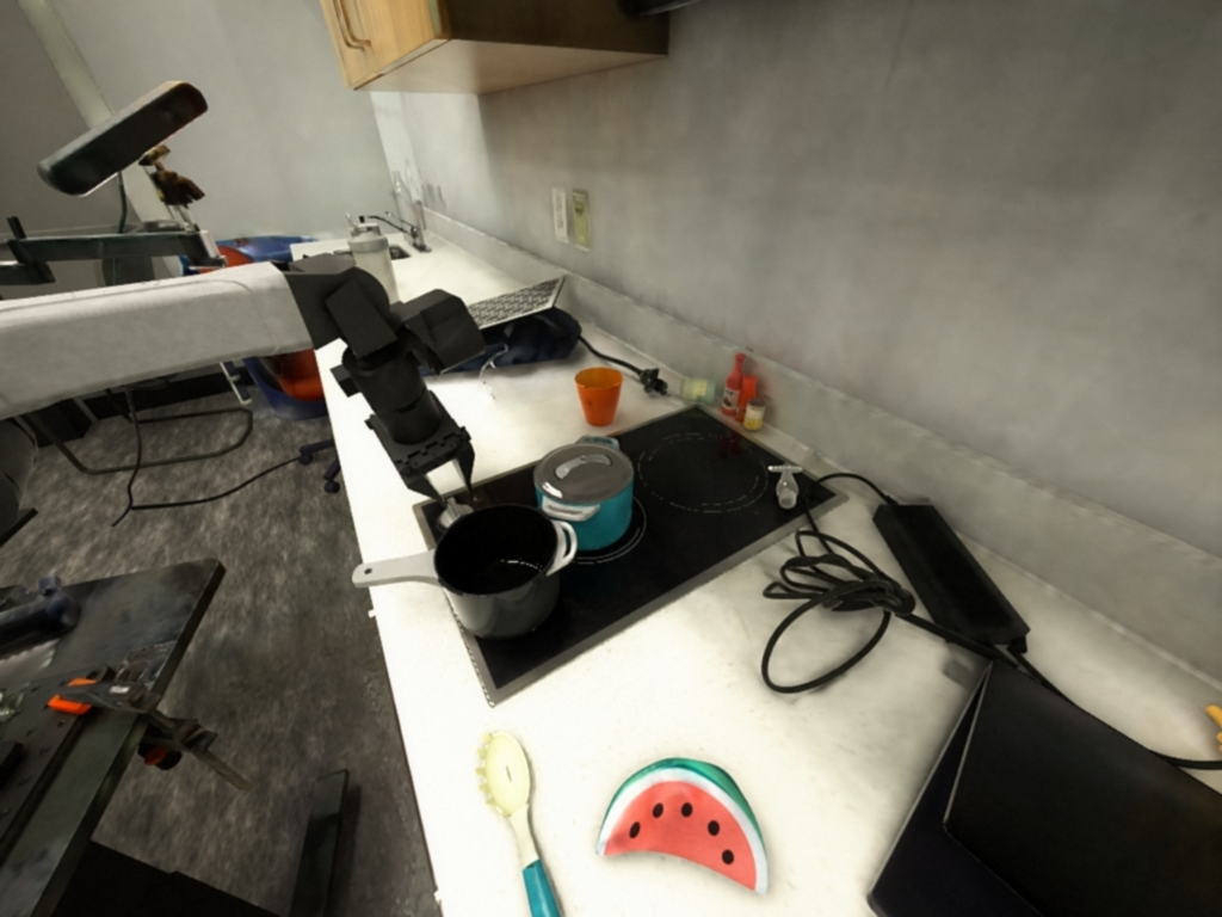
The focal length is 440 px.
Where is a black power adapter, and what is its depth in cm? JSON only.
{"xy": [956, 576], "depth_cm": 45.1}
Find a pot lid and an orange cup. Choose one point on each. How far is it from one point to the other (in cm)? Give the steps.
Pot lid: at (593, 473), depth ≈ 48.8 cm
Orange cup: at (591, 381), depth ≈ 75.1 cm
Difference across the image ≈ 14.8 cm
Depth difference = 75.1 - 48.8 = 26.3 cm
Distance = √(difference across the image² + depth difference²) = √(14.8² + 26.3²) = 30.2 cm
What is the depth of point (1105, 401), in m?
0.40
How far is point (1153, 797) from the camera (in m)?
0.29
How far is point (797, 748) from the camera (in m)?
0.35
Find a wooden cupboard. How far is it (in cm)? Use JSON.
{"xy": [392, 47], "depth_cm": 69.6}
